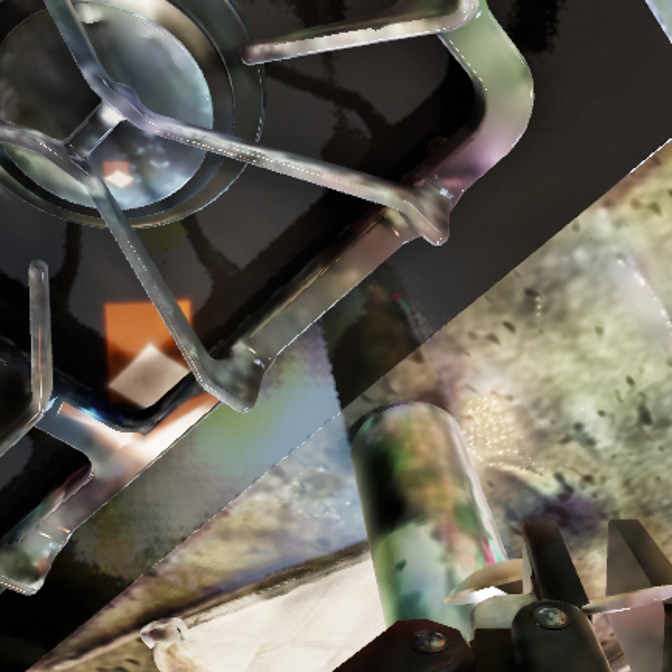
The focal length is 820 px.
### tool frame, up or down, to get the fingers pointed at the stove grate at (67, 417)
Down.

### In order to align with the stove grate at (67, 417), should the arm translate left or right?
Left.

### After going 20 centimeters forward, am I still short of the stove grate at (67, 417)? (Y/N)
N.

